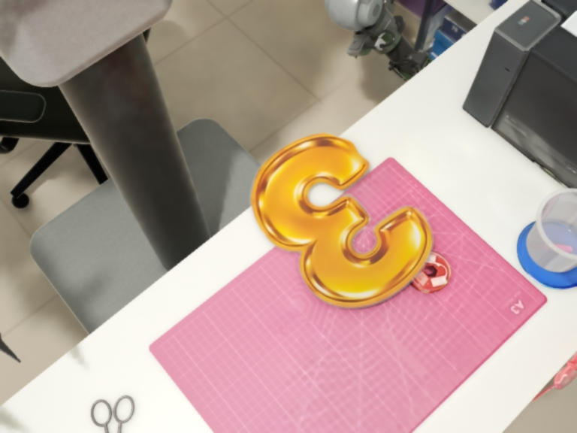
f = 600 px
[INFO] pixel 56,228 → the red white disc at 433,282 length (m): 0.98
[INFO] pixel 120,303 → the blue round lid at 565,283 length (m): 0.93
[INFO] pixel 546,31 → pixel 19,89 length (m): 1.11
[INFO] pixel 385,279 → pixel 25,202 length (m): 1.28
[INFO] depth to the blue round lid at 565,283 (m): 0.83
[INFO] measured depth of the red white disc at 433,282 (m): 0.82
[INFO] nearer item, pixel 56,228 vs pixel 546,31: pixel 546,31
